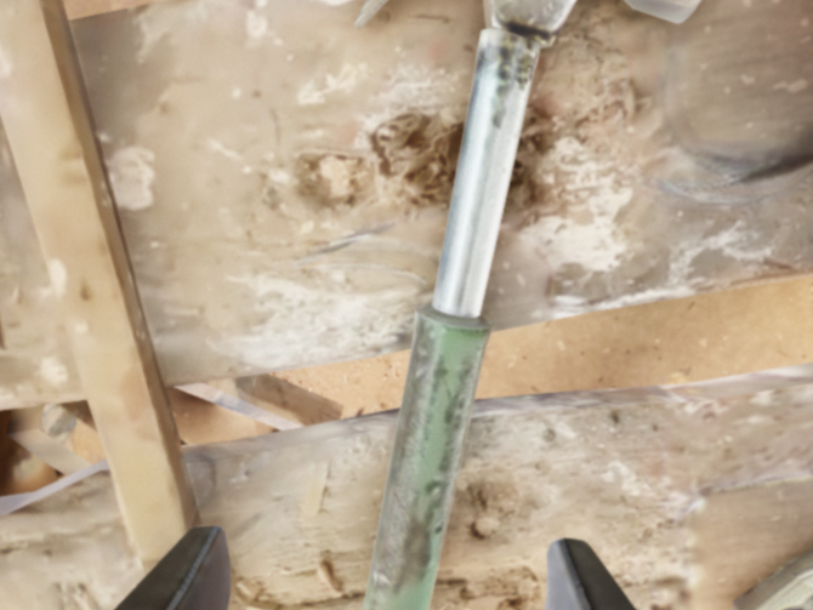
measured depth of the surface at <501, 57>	21.2 centimeters
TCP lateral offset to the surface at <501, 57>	Right by 3.2 centimeters
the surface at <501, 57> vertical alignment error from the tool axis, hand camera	Up by 4.6 centimeters
